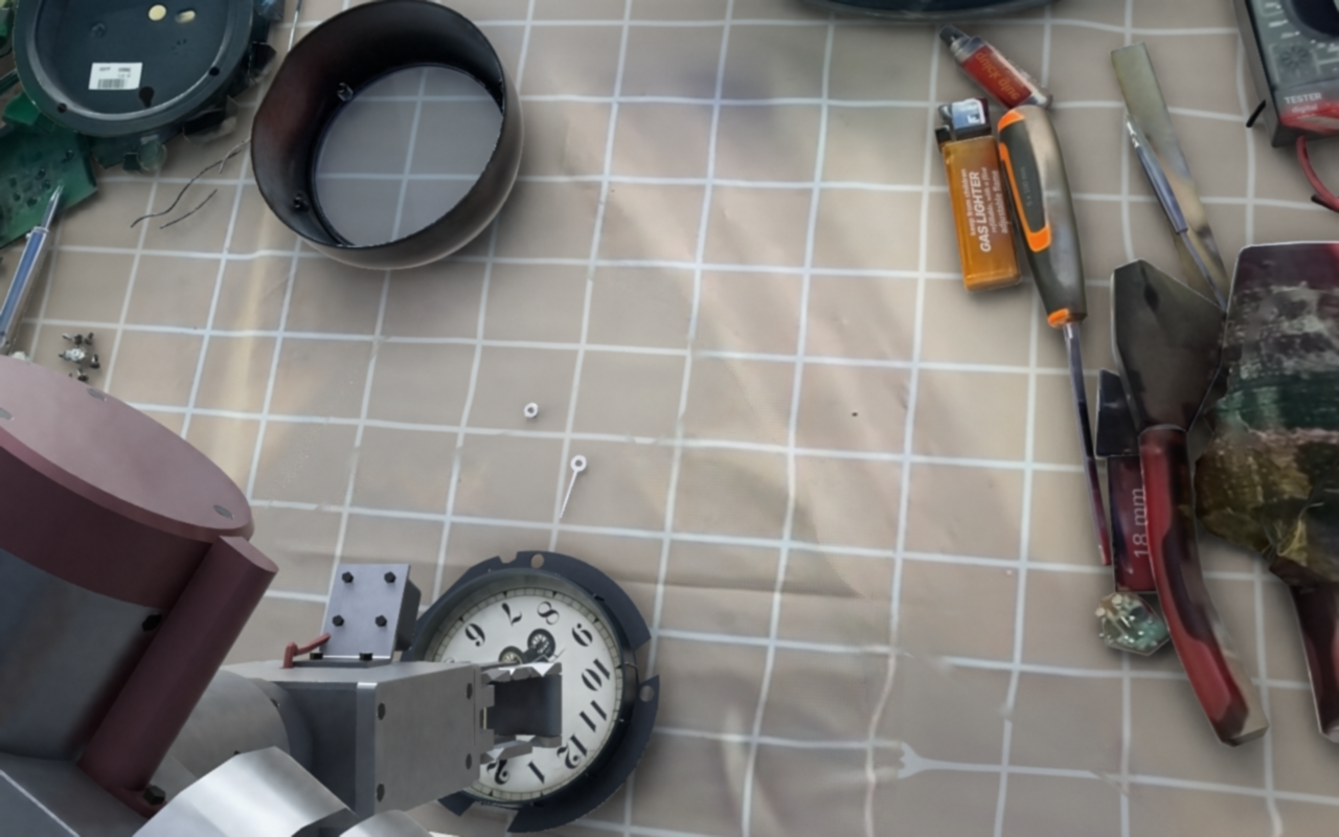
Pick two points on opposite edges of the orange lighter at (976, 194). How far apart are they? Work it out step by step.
Physical size: about 2.4 cm
Edges: (950, 199), (1005, 189)
Size in the image = sqrt((1005 - 950)^2 + (199 - 189)^2) = 56 px
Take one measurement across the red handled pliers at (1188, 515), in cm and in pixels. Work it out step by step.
Physical size: about 18.9 cm
Edges: (1163, 271), (1210, 722)
Size in the image = sqrt((1210 - 1163)^2 + (722 - 271)^2) = 453 px
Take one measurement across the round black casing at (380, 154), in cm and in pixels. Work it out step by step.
Physical size: about 13.9 cm
Edges: (328, 256), (456, 10)
Size in the image = sqrt((456 - 328)^2 + (256 - 10)^2) = 277 px
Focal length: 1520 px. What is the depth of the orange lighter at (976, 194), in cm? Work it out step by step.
Distance = focal length * physical size / size in the image = 1520 * 2.4 / 56 = 65.1 cm
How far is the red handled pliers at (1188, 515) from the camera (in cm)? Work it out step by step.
Distance = focal length * physical size / size in the image = 1520 * 18.9 / 453 = 63.4 cm
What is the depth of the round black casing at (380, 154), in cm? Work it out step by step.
Distance = focal length * physical size / size in the image = 1520 * 13.9 / 277 = 76.3 cm
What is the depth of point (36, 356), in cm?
80.7
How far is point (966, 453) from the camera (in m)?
0.668
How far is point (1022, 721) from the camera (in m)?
0.632
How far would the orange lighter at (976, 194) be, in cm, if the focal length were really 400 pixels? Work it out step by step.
Distance = focal length * physical size / size in the image = 400 * 2.4 / 56 = 17.1 cm
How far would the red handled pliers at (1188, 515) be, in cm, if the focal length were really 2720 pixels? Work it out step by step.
Distance = focal length * physical size / size in the image = 2720 * 18.9 / 453 = 113.5 cm
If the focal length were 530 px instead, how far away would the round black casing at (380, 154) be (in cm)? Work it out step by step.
Distance = focal length * physical size / size in the image = 530 * 13.9 / 277 = 26.6 cm
